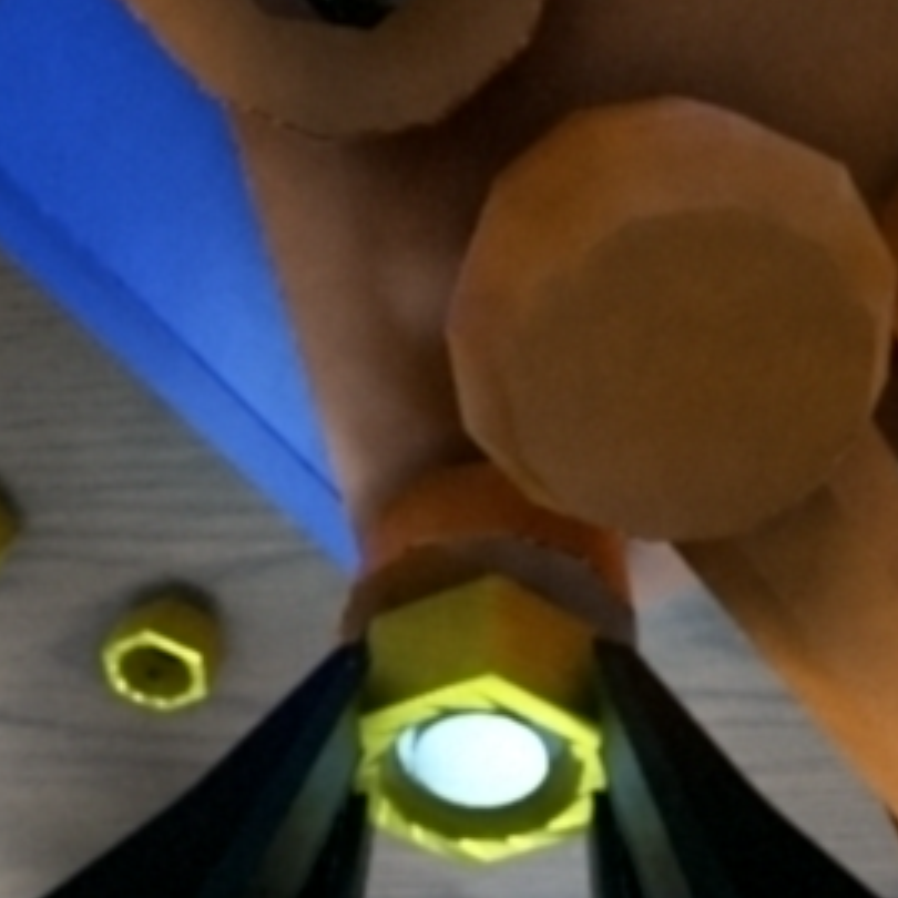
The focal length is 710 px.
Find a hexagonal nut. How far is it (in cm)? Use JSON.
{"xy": [483, 623], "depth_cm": 8.0}
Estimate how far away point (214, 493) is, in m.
0.21
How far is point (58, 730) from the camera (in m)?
0.26
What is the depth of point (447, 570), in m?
0.09
